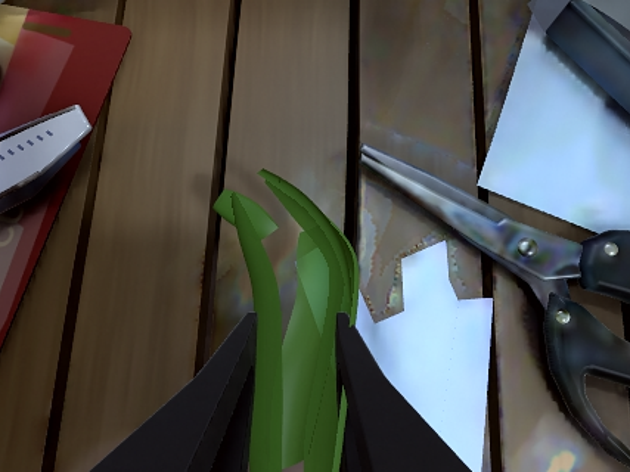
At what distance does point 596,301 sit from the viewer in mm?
147

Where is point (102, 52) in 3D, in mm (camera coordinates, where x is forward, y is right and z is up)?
(163, -90, 78)

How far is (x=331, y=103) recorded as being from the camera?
0.16m

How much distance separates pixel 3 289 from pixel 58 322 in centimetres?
2.4

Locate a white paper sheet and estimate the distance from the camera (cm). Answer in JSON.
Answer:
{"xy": [627, 183], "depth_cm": 15.4}

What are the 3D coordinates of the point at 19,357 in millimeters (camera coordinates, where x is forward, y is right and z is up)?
(141, -108, -45)

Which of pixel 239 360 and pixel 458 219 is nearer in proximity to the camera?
pixel 239 360

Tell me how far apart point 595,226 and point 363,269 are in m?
0.09

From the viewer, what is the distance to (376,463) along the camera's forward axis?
0.06 metres

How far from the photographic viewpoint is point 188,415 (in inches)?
2.70

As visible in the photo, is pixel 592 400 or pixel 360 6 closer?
pixel 592 400

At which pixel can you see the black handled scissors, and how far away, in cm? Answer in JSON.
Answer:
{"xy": [598, 257], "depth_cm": 13.9}

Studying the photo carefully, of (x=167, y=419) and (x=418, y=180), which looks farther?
(x=418, y=180)

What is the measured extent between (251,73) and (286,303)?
0.10 meters

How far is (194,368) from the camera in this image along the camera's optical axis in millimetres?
141

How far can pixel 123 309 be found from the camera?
145 millimetres

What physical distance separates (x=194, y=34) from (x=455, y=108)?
11.7 cm

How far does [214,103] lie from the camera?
161 mm

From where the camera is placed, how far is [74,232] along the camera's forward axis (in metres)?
0.15
